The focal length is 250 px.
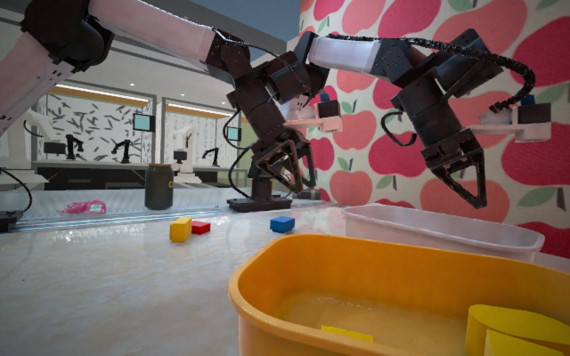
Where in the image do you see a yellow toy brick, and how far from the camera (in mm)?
(180,226), 410 mm

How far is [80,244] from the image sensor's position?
382 mm

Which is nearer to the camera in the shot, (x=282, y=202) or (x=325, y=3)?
(x=282, y=202)

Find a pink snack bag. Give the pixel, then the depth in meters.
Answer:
[92,206], 0.554 meters

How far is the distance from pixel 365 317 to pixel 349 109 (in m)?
0.781

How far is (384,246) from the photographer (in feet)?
0.810

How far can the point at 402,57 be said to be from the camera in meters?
0.395

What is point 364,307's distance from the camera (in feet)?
0.800

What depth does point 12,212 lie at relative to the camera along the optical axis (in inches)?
17.42

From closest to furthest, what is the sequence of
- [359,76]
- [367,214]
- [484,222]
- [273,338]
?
[273,338]
[484,222]
[367,214]
[359,76]

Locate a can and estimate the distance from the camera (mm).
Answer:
(153, 200), 620 mm

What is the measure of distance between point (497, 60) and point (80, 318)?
18.72 inches

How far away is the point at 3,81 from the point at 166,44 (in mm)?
239

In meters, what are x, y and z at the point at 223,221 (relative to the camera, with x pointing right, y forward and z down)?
(-0.140, 0.575, 0.098)

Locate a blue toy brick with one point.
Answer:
(284,223)

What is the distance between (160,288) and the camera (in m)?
0.267

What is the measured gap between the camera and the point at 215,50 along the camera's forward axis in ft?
1.311

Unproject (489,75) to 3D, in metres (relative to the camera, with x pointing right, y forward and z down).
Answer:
(0.270, 0.335, -0.136)

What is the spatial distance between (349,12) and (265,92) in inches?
27.78

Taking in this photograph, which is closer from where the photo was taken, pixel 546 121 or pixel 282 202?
pixel 546 121

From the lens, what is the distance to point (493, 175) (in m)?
0.579
